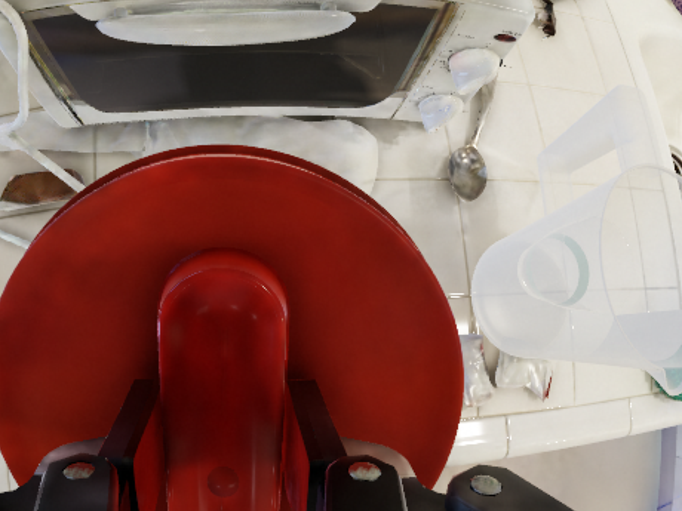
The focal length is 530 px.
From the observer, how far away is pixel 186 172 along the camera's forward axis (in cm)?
10.4

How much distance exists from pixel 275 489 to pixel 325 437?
27mm

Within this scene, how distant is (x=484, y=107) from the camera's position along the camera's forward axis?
511 mm

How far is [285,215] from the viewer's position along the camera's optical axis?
11.1 centimetres

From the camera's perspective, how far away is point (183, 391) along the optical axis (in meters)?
0.10

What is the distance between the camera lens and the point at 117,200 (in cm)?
10.2

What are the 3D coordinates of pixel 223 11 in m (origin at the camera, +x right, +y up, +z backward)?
(-0.064, 0.152, -0.297)

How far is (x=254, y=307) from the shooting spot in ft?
0.33

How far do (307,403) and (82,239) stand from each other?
0.193 ft

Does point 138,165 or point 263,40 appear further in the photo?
point 263,40

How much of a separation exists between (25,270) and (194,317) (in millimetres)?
40

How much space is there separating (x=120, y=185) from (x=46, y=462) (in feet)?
0.19

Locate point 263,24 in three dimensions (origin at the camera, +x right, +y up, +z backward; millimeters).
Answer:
(-39, 135, -287)

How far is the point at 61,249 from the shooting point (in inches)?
4.00

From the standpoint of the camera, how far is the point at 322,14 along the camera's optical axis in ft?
0.96

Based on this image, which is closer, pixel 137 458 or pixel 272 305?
pixel 137 458
